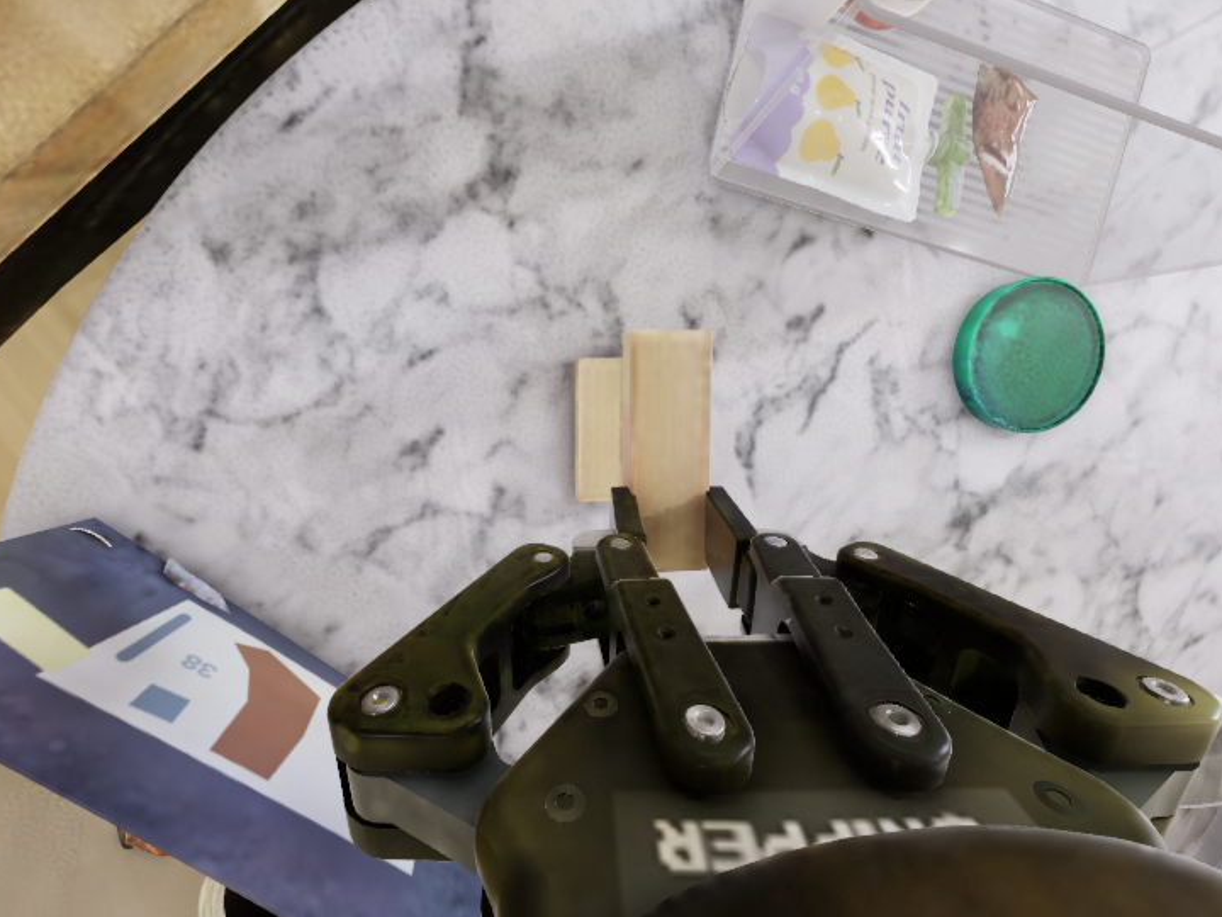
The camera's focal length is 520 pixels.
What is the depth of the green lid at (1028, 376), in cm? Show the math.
Real span ≈ 8.9 cm
Edge pixels: (1028, 278), (1028, 433)
Span in pixels = 433 − 278 = 155 px
Depth = focal length × real span ÷ span in pixels = 520 × 8.9 ÷ 155 = 29.9 cm
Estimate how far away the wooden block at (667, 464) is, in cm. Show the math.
Real span ≈ 7.4 cm
Edge pixels: (667, 329), (667, 572)
Span in pixels = 572 − 329 = 243 px
Depth = focal length × real span ÷ span in pixels = 520 × 7.4 ÷ 243 = 15.8 cm
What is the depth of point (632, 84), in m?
0.264
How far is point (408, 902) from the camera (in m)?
0.194
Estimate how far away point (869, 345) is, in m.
0.297
